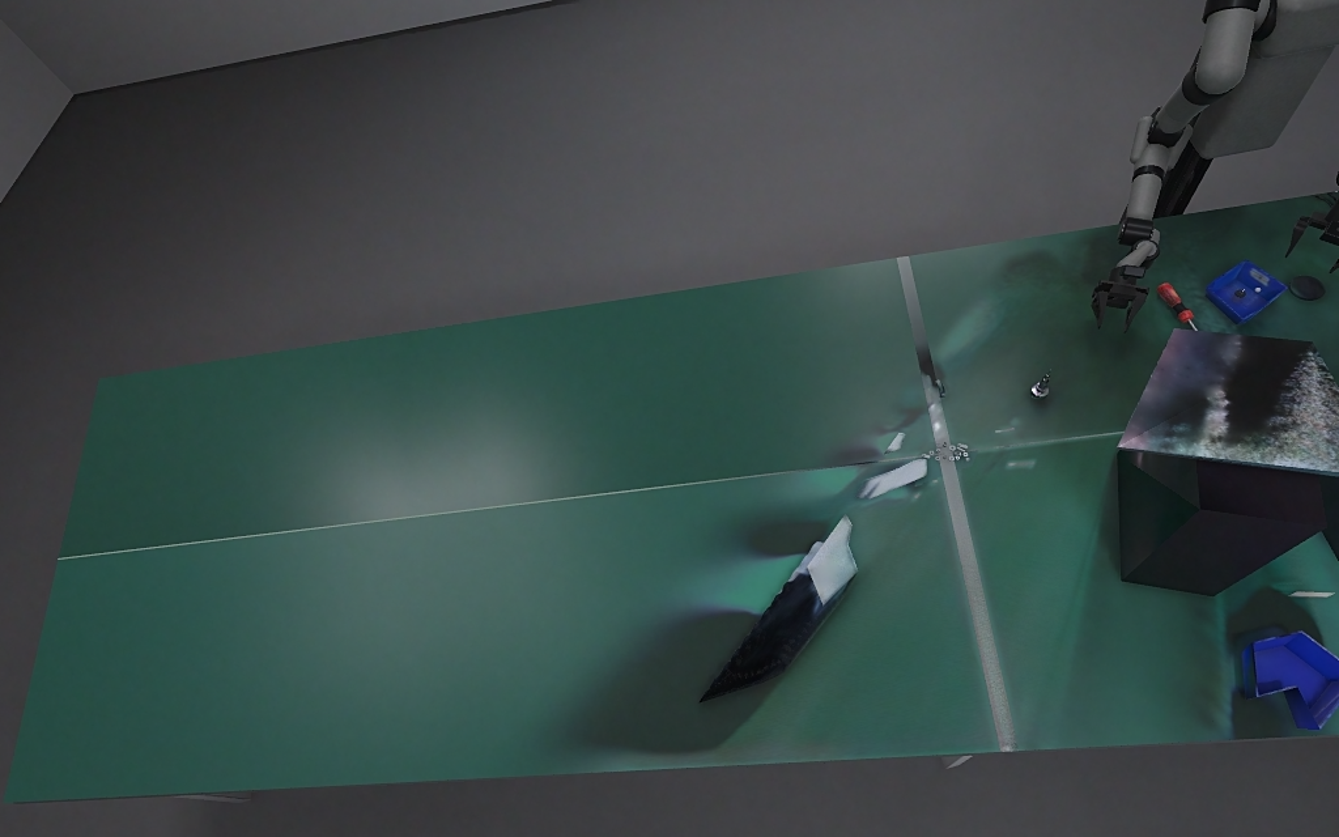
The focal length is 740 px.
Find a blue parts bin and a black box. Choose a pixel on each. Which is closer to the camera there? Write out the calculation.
Blue parts bin: at (1274, 671), depth ≈ 135.0 cm
Black box: at (1190, 502), depth ≈ 120.9 cm
Comparison: 120.9 < 135.0
Closer: black box
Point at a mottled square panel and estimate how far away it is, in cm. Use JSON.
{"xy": [1242, 399], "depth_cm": 123.9}
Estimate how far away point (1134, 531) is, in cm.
144.1
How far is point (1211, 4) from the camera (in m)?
1.51
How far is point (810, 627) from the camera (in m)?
1.51
